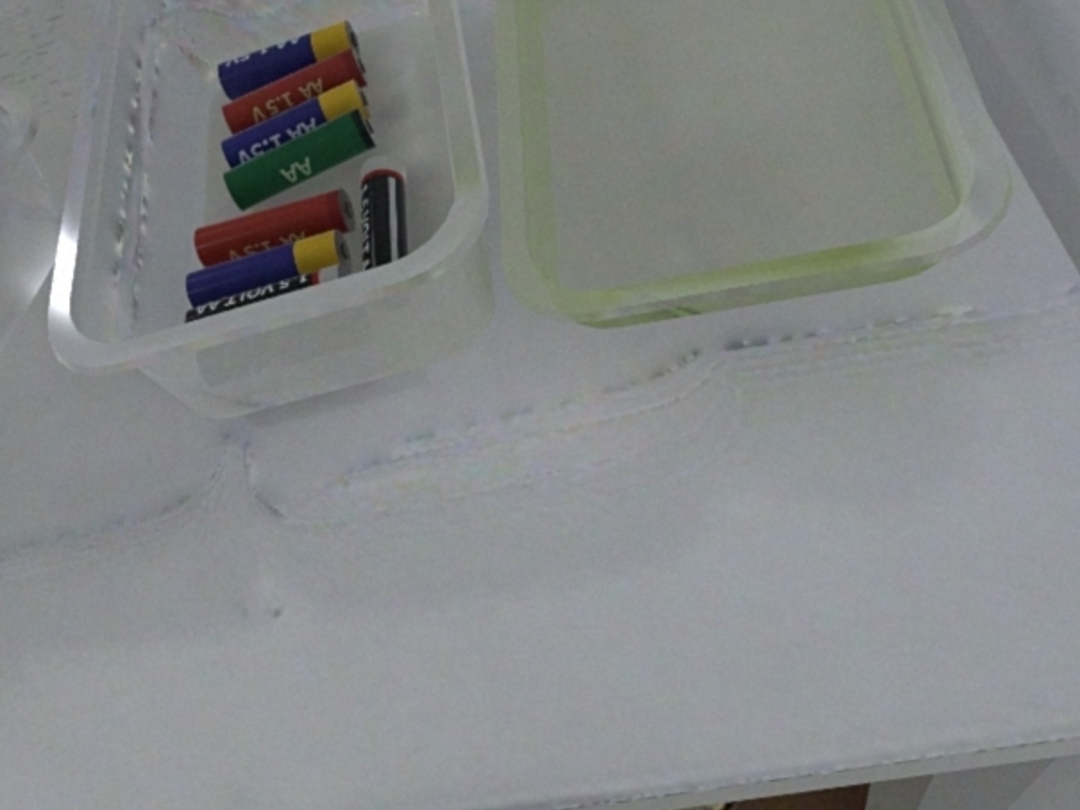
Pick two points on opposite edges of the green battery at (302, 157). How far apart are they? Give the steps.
True size ≈ 4.9 cm
Edge pixels: (230, 193), (371, 125)
Size in the image = √((371 − 230)² + (193 − 125)²) = 157 px
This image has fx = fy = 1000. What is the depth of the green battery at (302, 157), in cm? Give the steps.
Depth = focal length × true size ÷ size in the image = 1000 × 4.9 ÷ 157 = 31.2 cm
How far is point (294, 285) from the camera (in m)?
0.284
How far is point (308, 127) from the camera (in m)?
0.322
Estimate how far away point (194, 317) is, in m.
0.290
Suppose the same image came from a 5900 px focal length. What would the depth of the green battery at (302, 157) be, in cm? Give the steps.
Depth = focal length × true size ÷ size in the image = 5900 × 4.9 ÷ 157 = 184.1 cm
